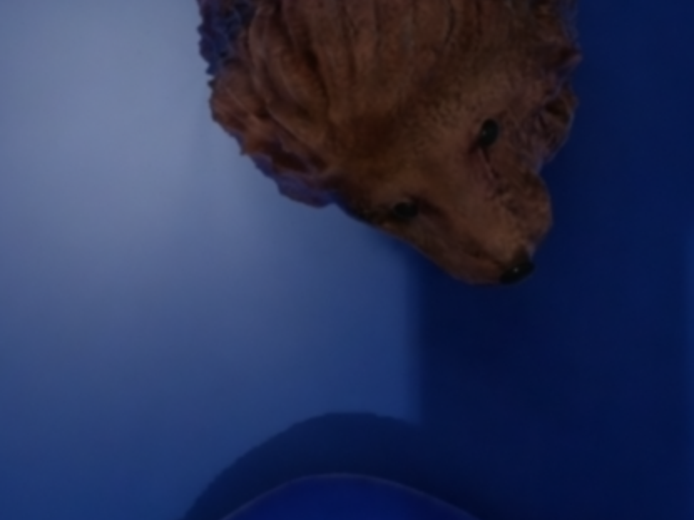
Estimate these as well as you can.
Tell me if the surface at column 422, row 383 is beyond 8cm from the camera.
Yes.

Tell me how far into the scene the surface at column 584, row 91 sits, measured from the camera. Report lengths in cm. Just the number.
19.2

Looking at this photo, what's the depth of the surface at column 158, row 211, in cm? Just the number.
19.2

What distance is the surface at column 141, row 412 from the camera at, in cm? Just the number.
19.5

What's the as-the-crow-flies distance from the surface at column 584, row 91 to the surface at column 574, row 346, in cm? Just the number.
3.0

